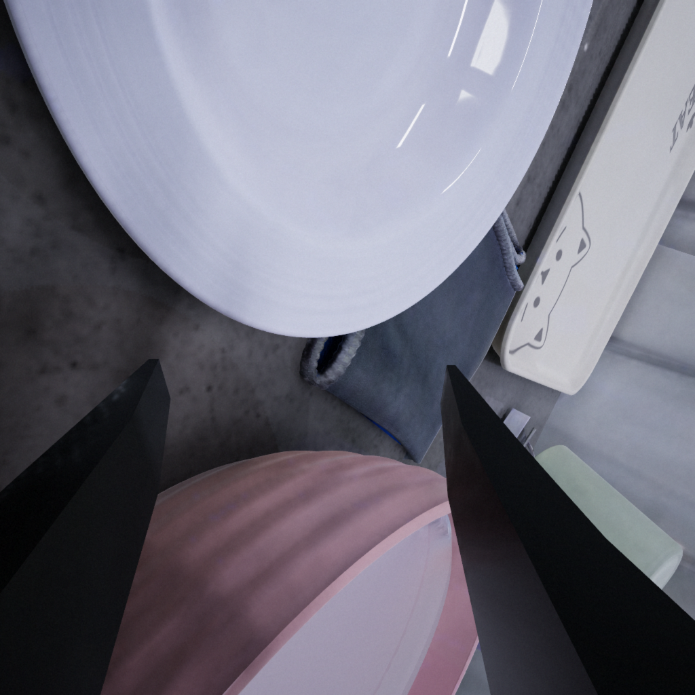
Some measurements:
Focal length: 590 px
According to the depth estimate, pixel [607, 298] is 56.5 centimeters from the camera.
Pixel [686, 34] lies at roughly 43.6 centimeters from the camera.
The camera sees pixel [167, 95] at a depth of 12.2 centimeters.
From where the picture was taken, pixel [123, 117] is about 11.3 centimeters away.
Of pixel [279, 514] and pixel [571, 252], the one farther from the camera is pixel [571, 252].
